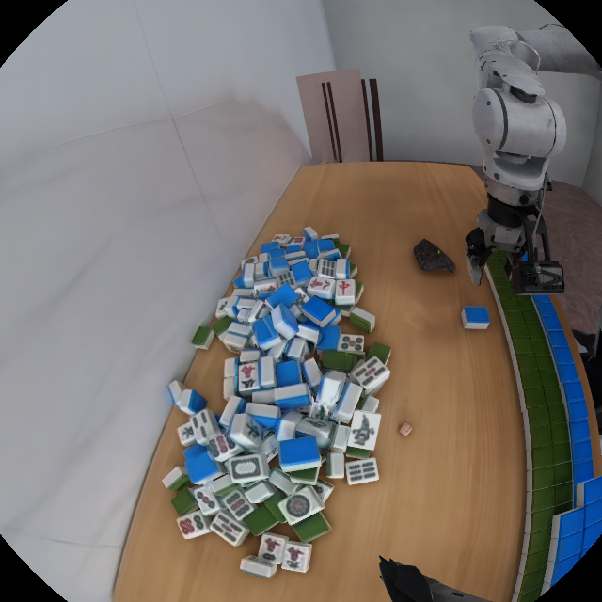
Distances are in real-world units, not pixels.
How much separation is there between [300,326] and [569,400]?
43.4 cm

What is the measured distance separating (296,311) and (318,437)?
19.8 centimetres

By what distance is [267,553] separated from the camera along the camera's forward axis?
19.8cm

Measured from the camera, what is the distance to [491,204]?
25.9 cm

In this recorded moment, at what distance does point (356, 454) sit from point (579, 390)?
14.18 inches

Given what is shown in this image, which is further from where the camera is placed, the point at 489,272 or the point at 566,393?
the point at 489,272

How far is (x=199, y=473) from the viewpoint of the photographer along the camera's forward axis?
10.02 inches

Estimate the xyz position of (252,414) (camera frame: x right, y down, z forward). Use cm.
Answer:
(-5.9, 13.7, 29.4)

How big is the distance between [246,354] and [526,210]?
1.381 feet

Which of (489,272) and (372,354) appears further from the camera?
(489,272)

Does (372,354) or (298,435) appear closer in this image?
(298,435)

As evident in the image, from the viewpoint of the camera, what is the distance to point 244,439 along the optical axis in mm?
263

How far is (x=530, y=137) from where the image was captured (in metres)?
0.16

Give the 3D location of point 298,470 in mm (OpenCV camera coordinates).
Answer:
(-3, 185, 245)

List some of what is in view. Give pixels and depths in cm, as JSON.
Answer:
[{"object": "mahjong tile", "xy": [265, 381], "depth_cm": 32.3}, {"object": "blue tile", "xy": [570, 369], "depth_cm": 24.1}]

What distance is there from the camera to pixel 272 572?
180mm

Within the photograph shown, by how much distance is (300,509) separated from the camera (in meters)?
0.22

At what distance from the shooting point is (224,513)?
9.26 inches
